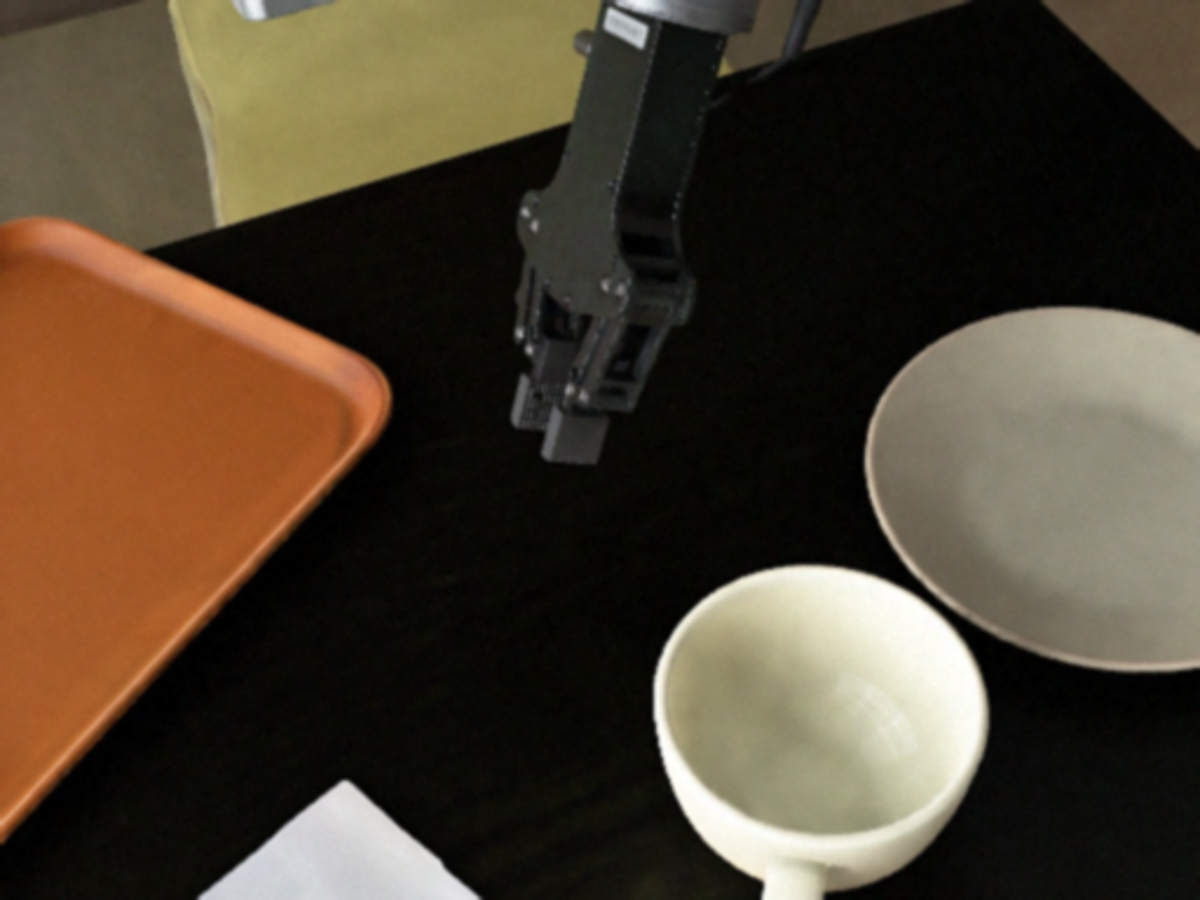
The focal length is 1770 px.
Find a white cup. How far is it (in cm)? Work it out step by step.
Position in the image: (791, 753)
Opposite edges: (750, 576), (897, 871)
Size in the image = √((897 − 750)² + (871 − 576)²) = 330 px
Real size ≈ 10.4 cm
Distance = focal length × real size / size in the image = 1770 × 10.4 / 330 = 55.8 cm
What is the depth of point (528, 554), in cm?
67.1
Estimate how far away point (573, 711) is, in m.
0.624
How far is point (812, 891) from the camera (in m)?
0.514
